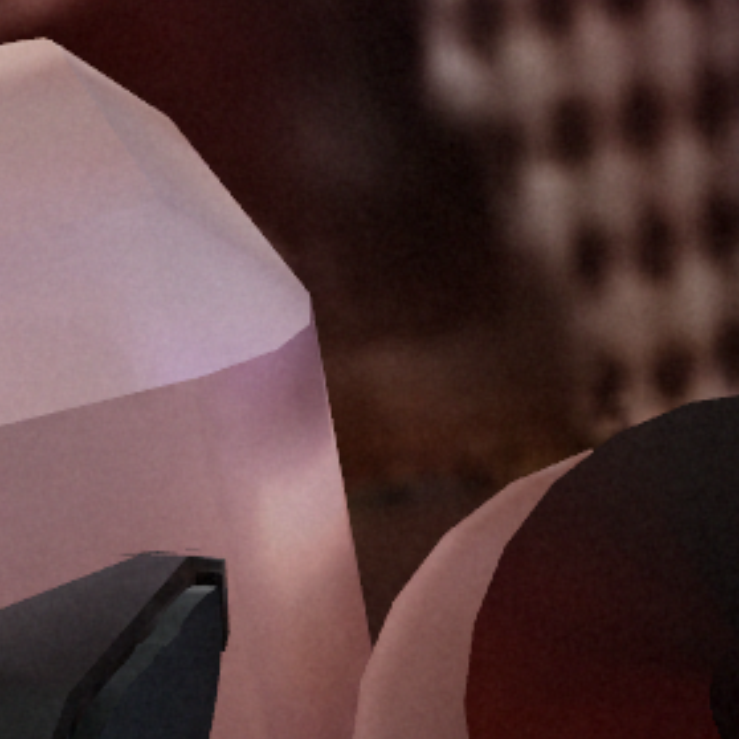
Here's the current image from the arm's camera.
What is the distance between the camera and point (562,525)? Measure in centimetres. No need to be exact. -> About 11 cm
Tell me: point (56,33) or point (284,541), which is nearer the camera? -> Point (284,541)
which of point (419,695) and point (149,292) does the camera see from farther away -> Point (149,292)
